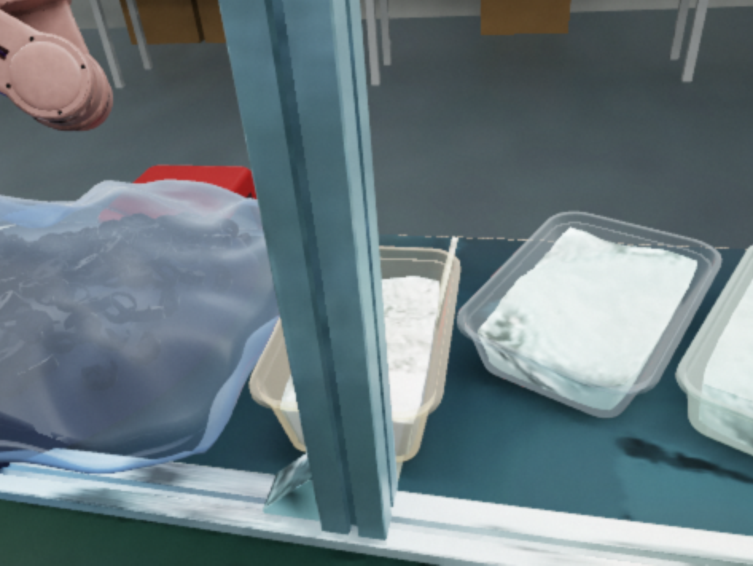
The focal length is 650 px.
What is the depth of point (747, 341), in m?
0.440
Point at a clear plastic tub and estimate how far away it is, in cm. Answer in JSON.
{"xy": [542, 378], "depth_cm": 45.9}
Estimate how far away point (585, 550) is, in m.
0.379
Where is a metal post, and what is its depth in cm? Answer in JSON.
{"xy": [338, 335], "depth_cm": 29.8}
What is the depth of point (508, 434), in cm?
45.1
